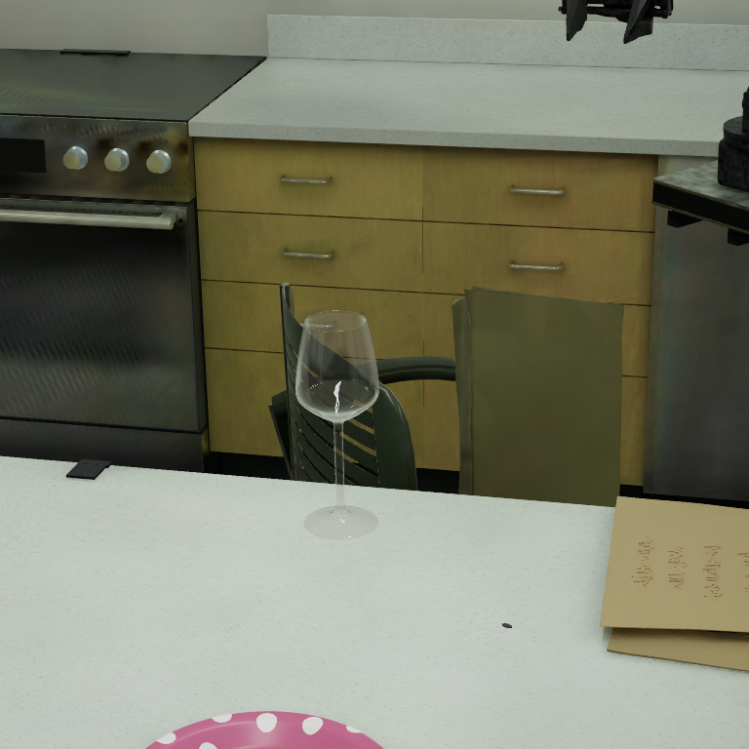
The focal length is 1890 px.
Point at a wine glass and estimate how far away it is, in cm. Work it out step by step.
Pixel: (349, 355)
Edges: (337, 310), (337, 539)
Apparent span = 539 − 310 = 229 px
True span ≈ 23.5 cm
Depth = focal length × true span / apparent span = 1890 × 23.5 / 229 = 194.0 cm
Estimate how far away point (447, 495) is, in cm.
201.5
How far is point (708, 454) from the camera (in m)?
3.81
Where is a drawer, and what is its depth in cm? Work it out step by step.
Pixel: (370, 252)
Edges: (199, 245), (423, 255)
Apparent span = √((423 − 199)² + (255 − 245)²) = 224 px
True span ≈ 47.4 cm
Depth = focal length × true span / apparent span = 1890 × 47.4 / 224 = 399.9 cm
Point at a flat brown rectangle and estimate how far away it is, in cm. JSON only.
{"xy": [672, 569], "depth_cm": 181.1}
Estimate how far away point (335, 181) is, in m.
3.81
